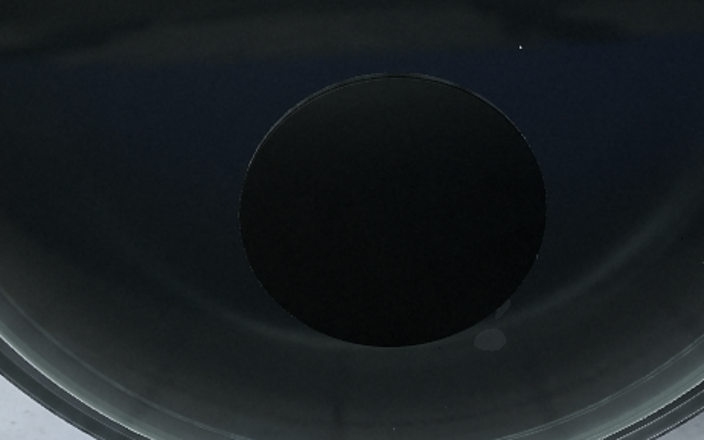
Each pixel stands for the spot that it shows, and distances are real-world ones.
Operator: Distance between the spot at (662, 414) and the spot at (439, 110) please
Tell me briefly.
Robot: Somewhere around 15.8 centimeters.
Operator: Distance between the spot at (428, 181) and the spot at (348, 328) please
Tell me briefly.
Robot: Somewhere around 3.6 centimeters.
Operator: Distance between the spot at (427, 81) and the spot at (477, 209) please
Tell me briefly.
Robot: Somewhere around 2.6 centimeters.
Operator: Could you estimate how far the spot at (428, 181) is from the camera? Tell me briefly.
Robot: Maybe 12.9 centimeters.
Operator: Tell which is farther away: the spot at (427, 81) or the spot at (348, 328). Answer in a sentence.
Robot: That's the spot at (348, 328).
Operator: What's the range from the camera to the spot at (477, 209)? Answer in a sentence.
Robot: It's about 13.2 centimeters away.
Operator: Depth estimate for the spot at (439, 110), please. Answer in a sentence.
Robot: It's 12.4 centimeters away.
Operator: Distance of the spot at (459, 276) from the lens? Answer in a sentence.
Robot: That's 13.9 centimeters.
